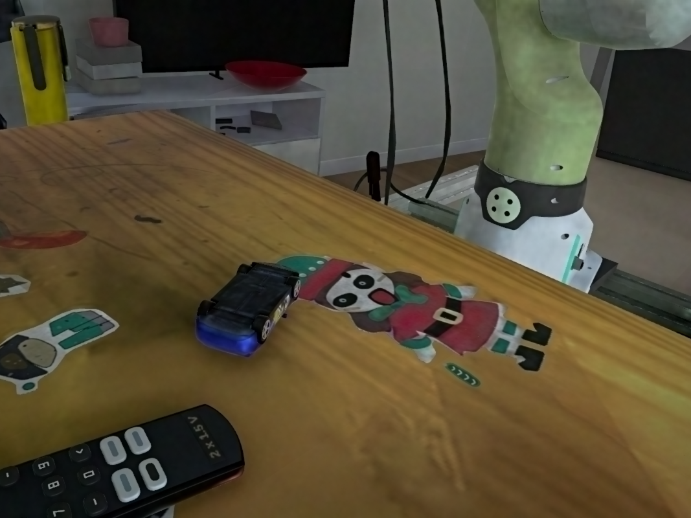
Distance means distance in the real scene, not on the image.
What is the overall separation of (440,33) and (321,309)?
1.721 feet

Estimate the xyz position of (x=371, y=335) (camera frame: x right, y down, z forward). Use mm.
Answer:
(13, 40, 306)

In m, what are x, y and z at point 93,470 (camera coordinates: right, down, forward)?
(-0.084, 0.070, 0.193)

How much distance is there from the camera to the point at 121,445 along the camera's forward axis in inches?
8.04

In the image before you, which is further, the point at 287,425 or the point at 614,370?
the point at 614,370

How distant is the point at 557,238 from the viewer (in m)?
0.651

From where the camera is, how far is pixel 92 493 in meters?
0.185

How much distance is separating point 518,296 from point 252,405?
18.2 cm

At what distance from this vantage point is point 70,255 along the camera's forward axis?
34.9 cm

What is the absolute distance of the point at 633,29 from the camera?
0.510 m

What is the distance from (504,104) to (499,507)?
19.36 inches

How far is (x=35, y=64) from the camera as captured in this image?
33.93 inches

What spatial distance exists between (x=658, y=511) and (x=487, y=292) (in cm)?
15.6

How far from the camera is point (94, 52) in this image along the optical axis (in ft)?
6.581

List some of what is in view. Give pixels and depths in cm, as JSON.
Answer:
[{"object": "pink container", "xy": [104, 32], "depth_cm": 201.7}, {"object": "toy car", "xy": [241, 315], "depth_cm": 27.0}, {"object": "barrier post", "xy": [44, 67], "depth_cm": 87.1}]

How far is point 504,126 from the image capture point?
0.627m

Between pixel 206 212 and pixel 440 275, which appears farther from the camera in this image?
pixel 206 212

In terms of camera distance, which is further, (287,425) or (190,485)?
(287,425)
